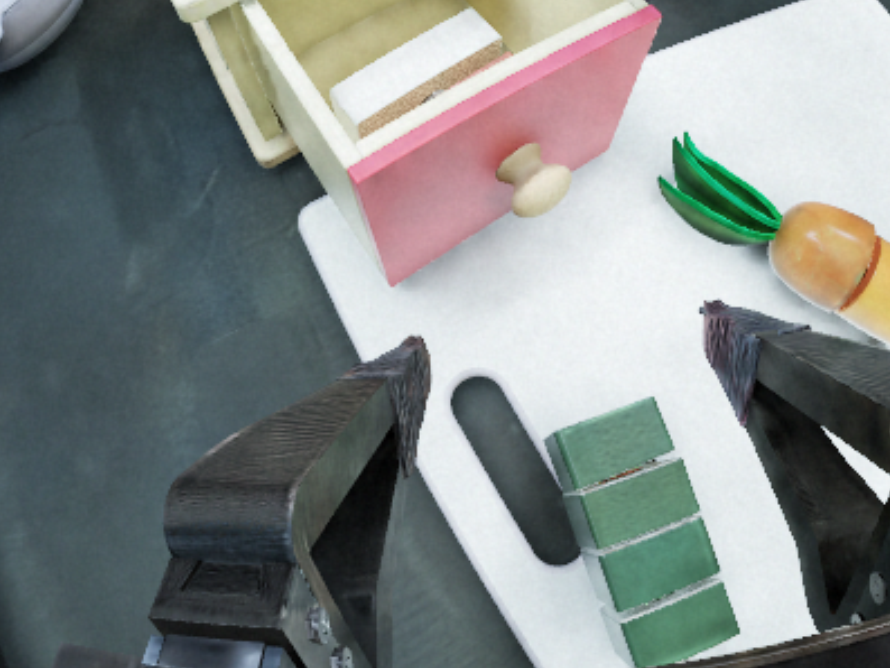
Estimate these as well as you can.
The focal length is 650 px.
To grab the orange toy carrot located at column 808, row 263, do I steer left or right? Reply in plain English.
Answer: Relative to the end effector, the orange toy carrot located at column 808, row 263 falls on the right.
Along the tool's pointing axis, how far past the tip is the green block located at column 649, row 507? [cm] Reply in plain English.
Answer: Along where the gripper points, the separation between its tips and the green block located at column 649, row 507 is 0.7cm.
Are the gripper fingertips closer than 70cm to the two-handled container located at column 12, row 21? Write 1 for yes and 0 for no.
Answer: 1
